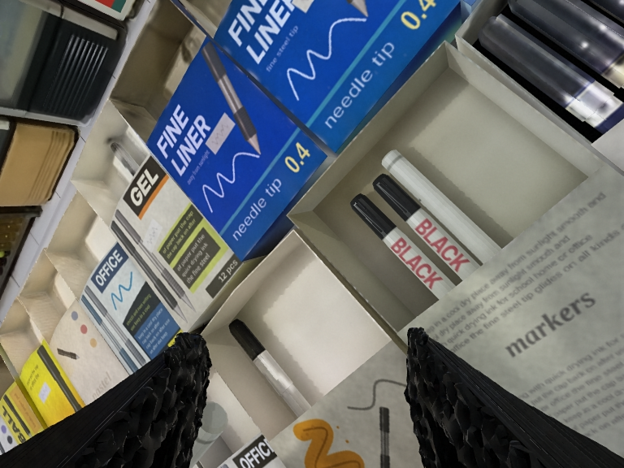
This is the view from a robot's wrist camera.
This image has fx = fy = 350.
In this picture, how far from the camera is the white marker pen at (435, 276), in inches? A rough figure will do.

6

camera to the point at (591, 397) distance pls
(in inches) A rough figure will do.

5

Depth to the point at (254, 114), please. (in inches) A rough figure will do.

7

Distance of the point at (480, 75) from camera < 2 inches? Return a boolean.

False

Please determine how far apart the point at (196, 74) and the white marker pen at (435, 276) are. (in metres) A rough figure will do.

0.16

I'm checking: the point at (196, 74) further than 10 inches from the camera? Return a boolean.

False

